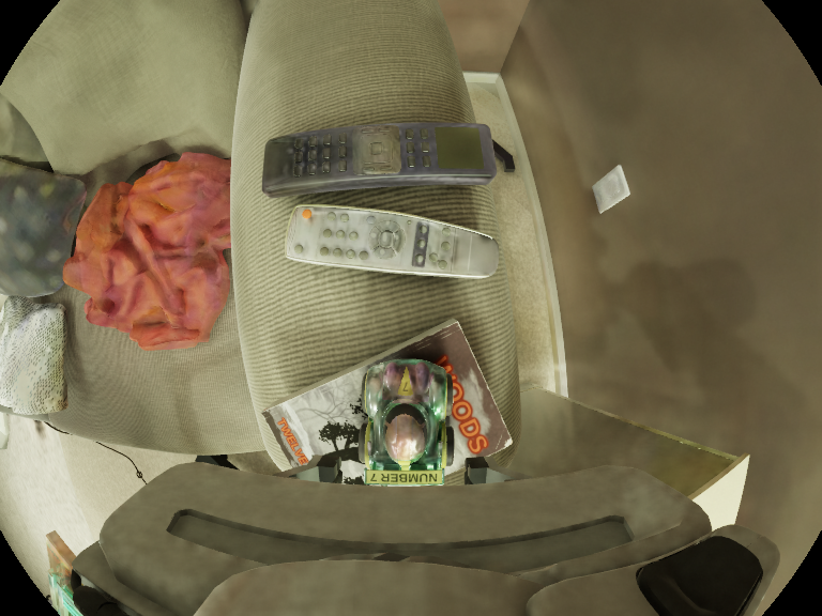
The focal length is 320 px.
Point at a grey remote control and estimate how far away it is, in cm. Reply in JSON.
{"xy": [365, 242], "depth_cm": 23.6}
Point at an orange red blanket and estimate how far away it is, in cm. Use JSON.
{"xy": [125, 234], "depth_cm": 39.7}
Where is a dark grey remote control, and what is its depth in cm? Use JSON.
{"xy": [317, 158], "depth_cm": 23.3}
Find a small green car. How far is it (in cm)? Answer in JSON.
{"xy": [397, 429], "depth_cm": 17.8}
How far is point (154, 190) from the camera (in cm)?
40.0
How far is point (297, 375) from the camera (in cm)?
27.1
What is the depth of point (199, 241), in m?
0.482
